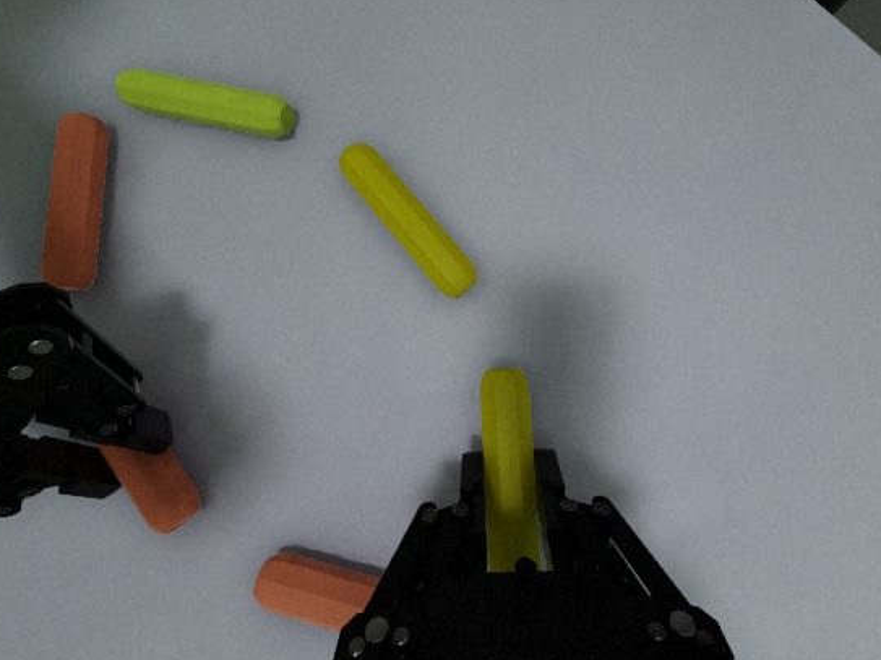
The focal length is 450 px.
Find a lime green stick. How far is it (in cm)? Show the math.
Pixel: (138, 86)
Edge pixels: (115, 84), (293, 119)
Span in pixels = √((293 - 115)² + (119 - 84)²) = 181 px
True span ≈ 8.4 cm
Depth = focal length × true span / span in pixels = 450 × 8.4 / 181 = 20.9 cm
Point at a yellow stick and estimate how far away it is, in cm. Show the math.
Pixel: (399, 221)
Edge pixels: (348, 147), (467, 290)
Span in pixels = √((467 - 348)² + (290 - 147)²) = 186 px
True span ≈ 8.3 cm
Depth = focal length × true span / span in pixels = 450 × 8.3 / 186 = 20.1 cm
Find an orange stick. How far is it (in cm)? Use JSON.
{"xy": [65, 242], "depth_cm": 19.9}
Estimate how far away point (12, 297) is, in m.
0.141
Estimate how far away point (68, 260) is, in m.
0.199
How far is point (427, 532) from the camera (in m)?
0.137
